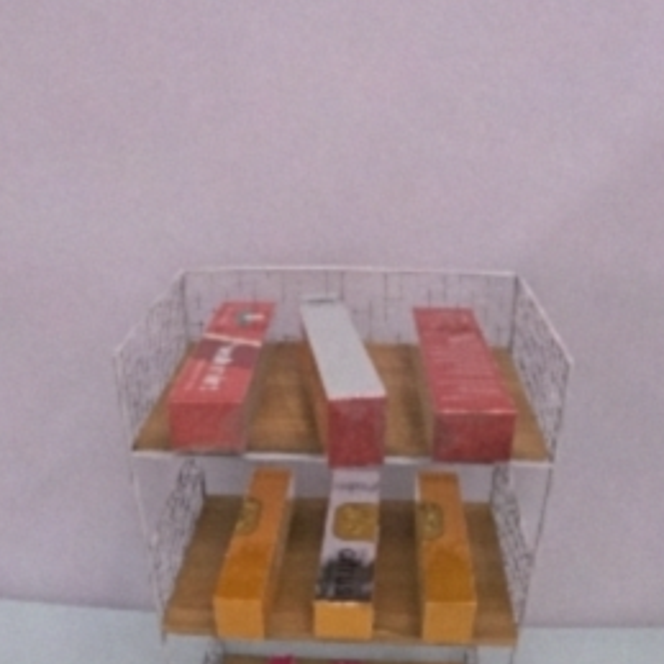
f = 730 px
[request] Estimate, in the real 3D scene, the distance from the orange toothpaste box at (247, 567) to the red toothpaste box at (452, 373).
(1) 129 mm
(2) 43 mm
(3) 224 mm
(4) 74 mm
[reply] 3
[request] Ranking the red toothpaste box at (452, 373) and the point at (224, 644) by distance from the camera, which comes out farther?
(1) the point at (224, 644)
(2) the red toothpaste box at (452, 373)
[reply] 1
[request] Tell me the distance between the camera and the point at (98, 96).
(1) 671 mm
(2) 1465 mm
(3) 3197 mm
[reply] 1
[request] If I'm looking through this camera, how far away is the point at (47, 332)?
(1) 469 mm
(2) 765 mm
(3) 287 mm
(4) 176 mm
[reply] 2
